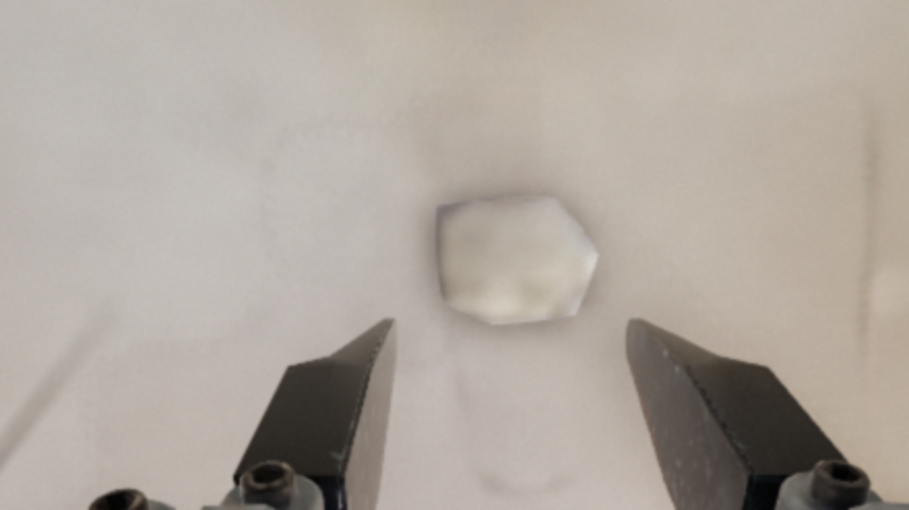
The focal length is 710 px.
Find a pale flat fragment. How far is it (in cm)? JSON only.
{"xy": [488, 240], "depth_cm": 15.9}
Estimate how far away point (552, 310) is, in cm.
16.5
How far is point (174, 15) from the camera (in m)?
0.15
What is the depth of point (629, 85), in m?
0.15
